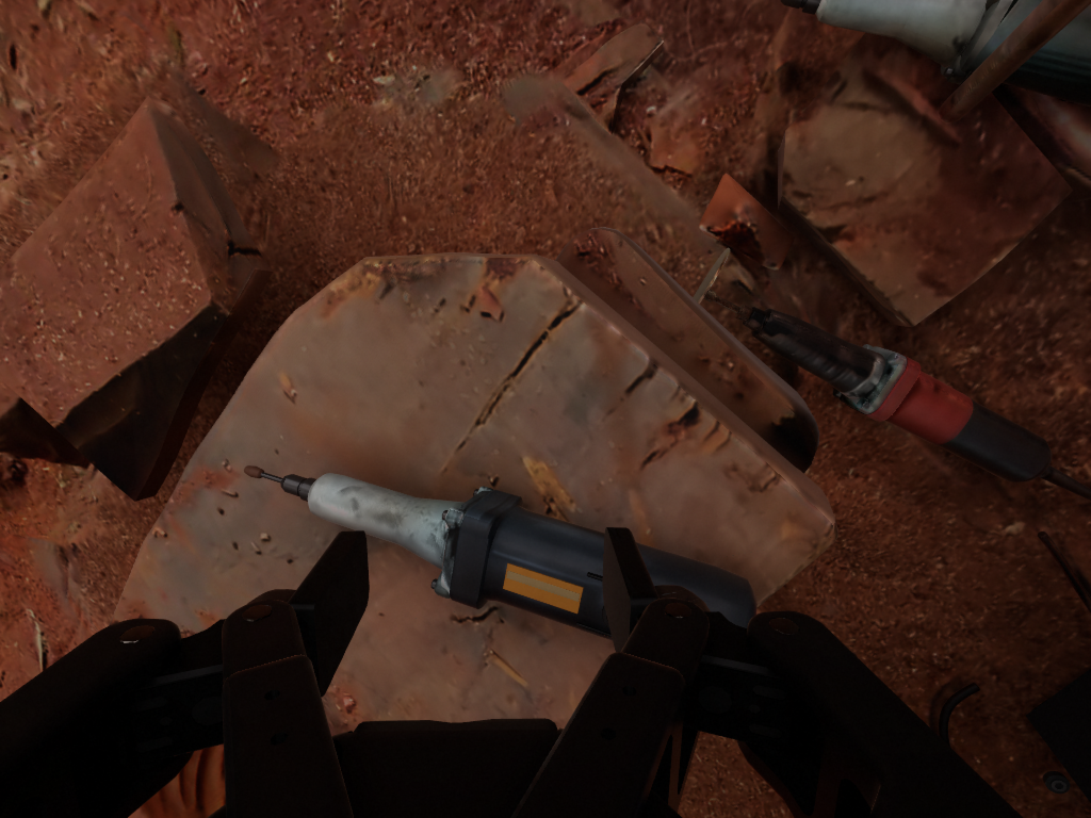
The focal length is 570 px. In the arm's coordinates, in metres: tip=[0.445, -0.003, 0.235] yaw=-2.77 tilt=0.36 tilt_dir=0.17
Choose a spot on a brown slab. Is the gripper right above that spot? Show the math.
Brown slab: pixel (762, 399)
Where the gripper would land: (625, 423)
Offset right in the image ≈ 0.085 m
Offset up in the image ≈ 0.012 m
Image right, in the arm's axes = (cos(yaw), sin(yaw)) = (cos(-2.77), sin(-2.77)) = (-0.932, -0.363)
Image up, in the arm's axes = (-sin(yaw), cos(yaw)) = (0.363, -0.932)
Move = offset right × image right + offset up × image up = 0.085 × (-0.932, -0.363) + 0.012 × (0.363, -0.932) = (-0.075, -0.042) m
Goal = tip + move = (0.445, -0.003) + (-0.075, -0.042) = (0.370, -0.045) m
Length of the move = √((-0.075)² + (-0.042)²) = 0.086 m
Lined up (within 0.02 m)? 0.086 ≥ 0.02, so no
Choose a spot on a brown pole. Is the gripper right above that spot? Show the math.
Brown pole: pixel (1015, 54)
Where the gripper would land: (625, 423)
Offset right in the image ≈ 0.215 m
Offset up in the image ≈ 0.227 m
Image right, in the arm's axes = (cos(yaw), sin(yaw)) = (cos(-2.77), sin(-2.77)) = (-0.932, -0.363)
Image up, in the arm's axes = (-sin(yaw), cos(yaw)) = (0.363, -0.932)
Move = offset right × image right + offset up × image up = 0.215 × (-0.932, -0.363) + 0.227 × (0.363, -0.932) = (-0.118, -0.290) m
Goal = tip + move = (0.445, -0.003) + (-0.118, -0.290) = (0.327, -0.293) m
Length of the move = √((-0.118)² + (-0.290)²) = 0.313 m
Lined up (within 0.02 m)? 0.313 ≥ 0.02, so no
